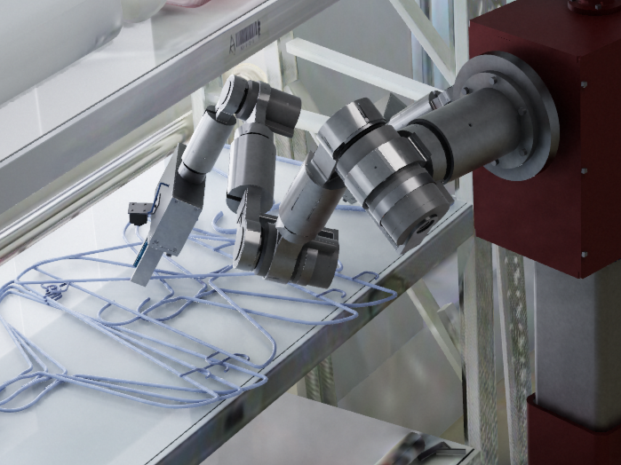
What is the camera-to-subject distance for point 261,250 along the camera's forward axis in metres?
2.725

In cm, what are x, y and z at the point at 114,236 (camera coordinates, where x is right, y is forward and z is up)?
(-28.1, 320.7, -0.6)

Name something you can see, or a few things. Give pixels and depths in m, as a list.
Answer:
- lilac hanger [76,280]: 3.062 m

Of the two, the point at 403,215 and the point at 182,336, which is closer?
the point at 403,215

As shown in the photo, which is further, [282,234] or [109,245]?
[109,245]

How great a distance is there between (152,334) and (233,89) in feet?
1.129

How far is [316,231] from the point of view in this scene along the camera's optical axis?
104.65 inches

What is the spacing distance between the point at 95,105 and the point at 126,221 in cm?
81.8

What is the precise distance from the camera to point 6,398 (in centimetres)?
280.9

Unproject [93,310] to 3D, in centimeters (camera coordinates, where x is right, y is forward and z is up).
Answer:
(-29.2, 301.7, -10.5)

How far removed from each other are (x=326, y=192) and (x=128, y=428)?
413mm

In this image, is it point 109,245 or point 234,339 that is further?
point 109,245

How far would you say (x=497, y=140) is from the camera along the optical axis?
2550mm

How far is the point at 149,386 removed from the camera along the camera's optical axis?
283.0cm

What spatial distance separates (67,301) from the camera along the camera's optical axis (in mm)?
3044

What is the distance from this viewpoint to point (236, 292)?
3.031m

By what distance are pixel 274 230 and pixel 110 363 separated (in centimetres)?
31.6

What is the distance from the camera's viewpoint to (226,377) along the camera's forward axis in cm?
284.0
